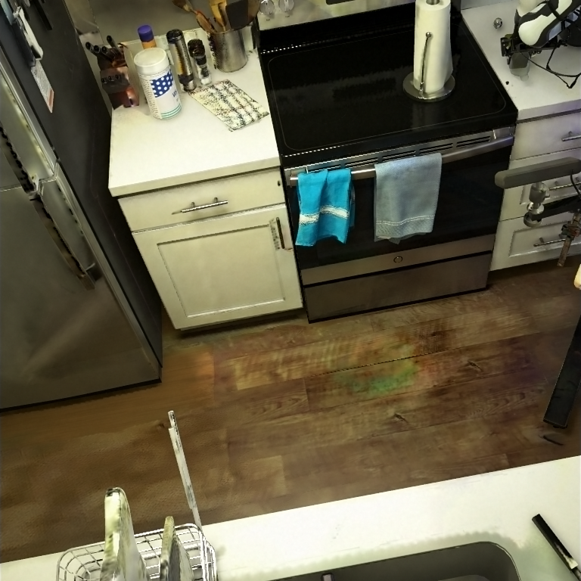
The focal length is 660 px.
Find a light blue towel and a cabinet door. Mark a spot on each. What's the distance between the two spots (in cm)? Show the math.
Light blue towel: at (404, 202), depth ≈ 216.7 cm
Cabinet door: at (254, 279), depth ≈ 251.4 cm
Difference across the image ≈ 56.8 cm
Depth difference = 251.4 − 216.7 = 34.7 cm
Straight-line distance = √(difference across the image² + depth difference²) = √(56.8² + 34.7²) = 66.6 cm
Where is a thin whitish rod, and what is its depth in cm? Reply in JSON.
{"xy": [176, 436], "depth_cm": 126.6}
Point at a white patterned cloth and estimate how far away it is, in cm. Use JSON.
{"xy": [242, 115], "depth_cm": 219.9}
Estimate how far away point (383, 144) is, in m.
2.07
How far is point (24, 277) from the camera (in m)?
2.05
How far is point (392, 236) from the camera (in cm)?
226.2
